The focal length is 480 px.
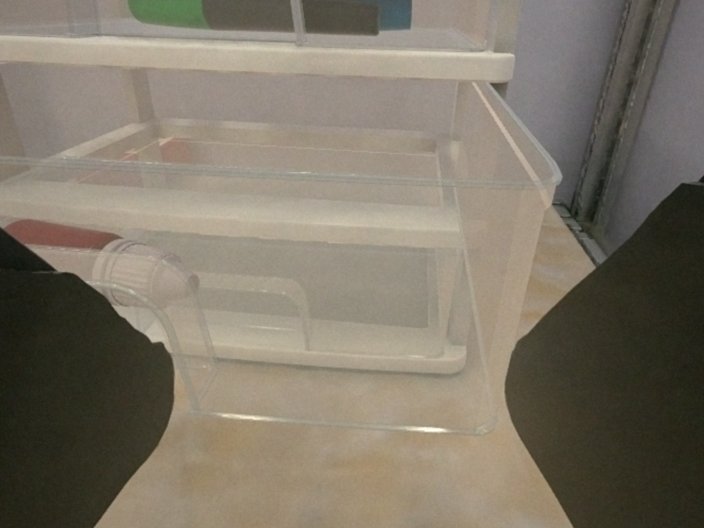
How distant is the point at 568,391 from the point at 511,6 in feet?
0.47

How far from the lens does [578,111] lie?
460mm

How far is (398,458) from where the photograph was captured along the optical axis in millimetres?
189

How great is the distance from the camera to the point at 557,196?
50.2 cm

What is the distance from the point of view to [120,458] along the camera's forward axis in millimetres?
79

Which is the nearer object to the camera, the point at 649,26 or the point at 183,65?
the point at 183,65

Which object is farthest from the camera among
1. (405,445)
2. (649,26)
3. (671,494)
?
(649,26)

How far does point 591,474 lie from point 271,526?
13.2 centimetres

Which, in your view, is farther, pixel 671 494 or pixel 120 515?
pixel 120 515

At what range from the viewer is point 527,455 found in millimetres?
191

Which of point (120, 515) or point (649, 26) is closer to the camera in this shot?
point (120, 515)

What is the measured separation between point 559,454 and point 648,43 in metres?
0.45

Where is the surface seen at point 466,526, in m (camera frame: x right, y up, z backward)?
(0.040, -0.090, -0.165)

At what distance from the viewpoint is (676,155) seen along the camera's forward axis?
1.213 ft

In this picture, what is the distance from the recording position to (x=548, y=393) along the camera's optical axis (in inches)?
3.10

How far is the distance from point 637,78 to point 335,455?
41.7cm

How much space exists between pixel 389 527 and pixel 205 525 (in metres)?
0.06

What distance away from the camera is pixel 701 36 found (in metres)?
0.35

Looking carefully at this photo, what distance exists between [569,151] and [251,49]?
15.99 inches

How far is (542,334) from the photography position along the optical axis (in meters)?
0.08

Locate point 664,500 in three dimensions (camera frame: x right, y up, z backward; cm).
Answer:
(3.3, -2.5, -5.0)

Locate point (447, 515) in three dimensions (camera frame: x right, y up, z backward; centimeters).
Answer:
(3.4, -8.8, -16.9)

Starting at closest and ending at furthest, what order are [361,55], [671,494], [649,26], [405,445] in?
1. [671,494]
2. [361,55]
3. [405,445]
4. [649,26]
